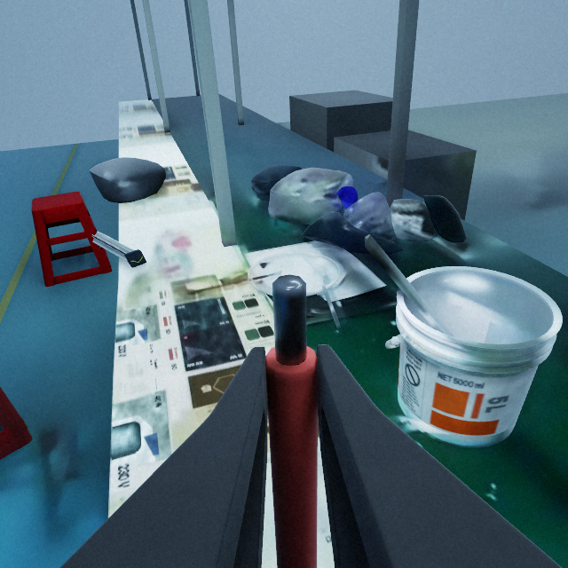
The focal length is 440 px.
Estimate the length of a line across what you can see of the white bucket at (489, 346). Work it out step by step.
Actual size ≈ 28.1 cm
Edges: (427, 435), (494, 270)
Apparent size = √((494 − 427)² + (435 − 270)²) = 178 px
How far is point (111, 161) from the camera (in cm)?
171.1
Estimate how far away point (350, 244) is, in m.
1.222
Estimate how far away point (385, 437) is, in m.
0.068
